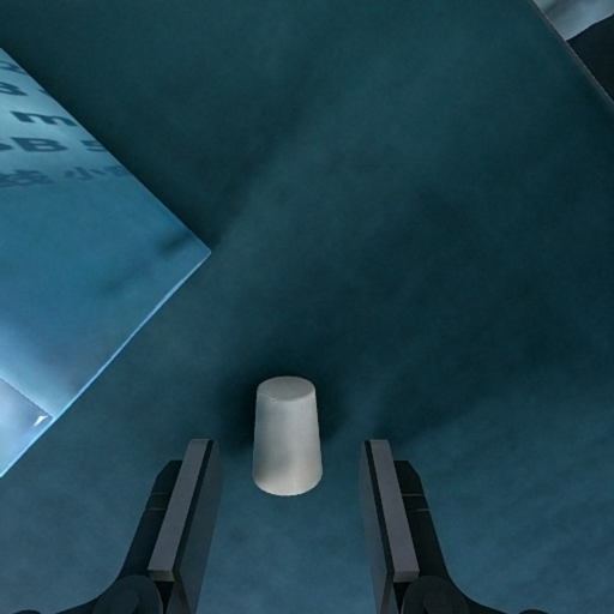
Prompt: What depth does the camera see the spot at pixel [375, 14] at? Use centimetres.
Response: 9

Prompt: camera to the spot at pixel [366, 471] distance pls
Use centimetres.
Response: 11

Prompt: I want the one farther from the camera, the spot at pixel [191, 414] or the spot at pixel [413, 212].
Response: spot at pixel [191, 414]

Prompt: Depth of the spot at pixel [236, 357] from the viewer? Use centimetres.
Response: 12

